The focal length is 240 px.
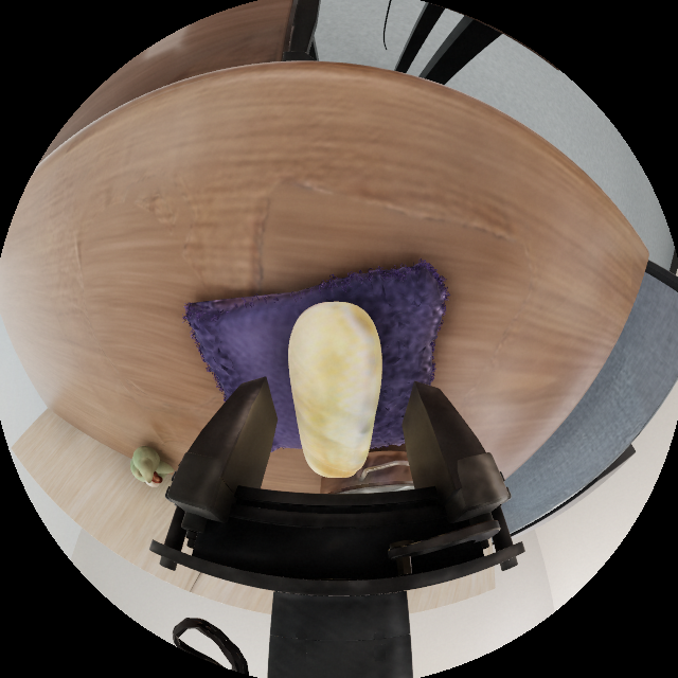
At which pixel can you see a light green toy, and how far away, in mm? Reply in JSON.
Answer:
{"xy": [150, 461], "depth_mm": 165}

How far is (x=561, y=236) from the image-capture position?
7.3 centimetres

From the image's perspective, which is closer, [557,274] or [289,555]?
[289,555]

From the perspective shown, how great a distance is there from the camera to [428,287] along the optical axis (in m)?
0.079

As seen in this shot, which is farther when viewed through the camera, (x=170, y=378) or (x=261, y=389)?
(x=170, y=378)

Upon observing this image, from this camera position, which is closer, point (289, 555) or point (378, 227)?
point (289, 555)

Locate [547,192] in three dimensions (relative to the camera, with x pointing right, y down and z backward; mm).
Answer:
(93, -66, -64)

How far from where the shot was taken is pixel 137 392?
0.442 feet

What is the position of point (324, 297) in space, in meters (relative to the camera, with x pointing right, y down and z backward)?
(-0.005, -0.015, -0.083)

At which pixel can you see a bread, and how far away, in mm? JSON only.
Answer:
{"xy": [328, 377], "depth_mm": 72}

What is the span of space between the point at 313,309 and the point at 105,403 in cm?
24.6

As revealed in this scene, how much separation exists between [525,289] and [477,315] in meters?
0.031

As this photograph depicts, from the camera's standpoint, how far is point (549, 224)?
7.1 centimetres

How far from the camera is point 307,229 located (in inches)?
3.20

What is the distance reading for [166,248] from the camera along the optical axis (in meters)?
0.082

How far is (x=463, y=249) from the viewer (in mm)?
83

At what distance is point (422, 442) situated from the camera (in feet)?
0.220

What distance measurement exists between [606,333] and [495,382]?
117 millimetres
